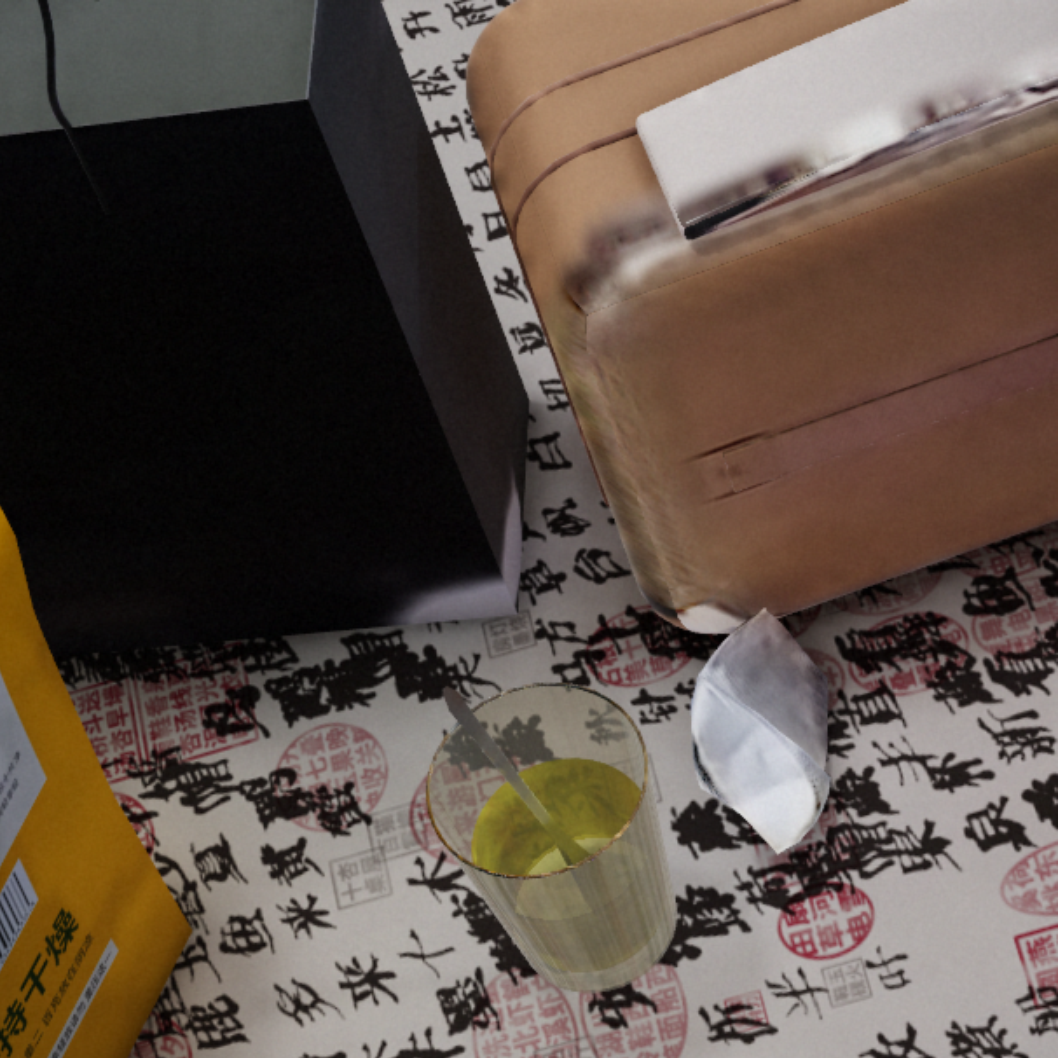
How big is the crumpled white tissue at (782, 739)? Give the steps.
Physical size ~ 6.2 cm
Opposite edges: (702, 671), (829, 780)
Size in pixels = sqrt((829 - 702)**2 + (780 - 671)**2) = 167 px
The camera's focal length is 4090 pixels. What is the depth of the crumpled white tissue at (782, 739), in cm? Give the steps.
Distance = focal length * physical size / size in pixels = 4090 * 6.2 / 167 = 151.8 cm
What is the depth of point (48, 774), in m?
1.414
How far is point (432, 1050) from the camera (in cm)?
148.3
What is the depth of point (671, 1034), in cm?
146.2
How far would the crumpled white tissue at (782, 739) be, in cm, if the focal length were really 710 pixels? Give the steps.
Distance = focal length * physical size / size in pixels = 710 * 6.2 / 167 = 26.4 cm
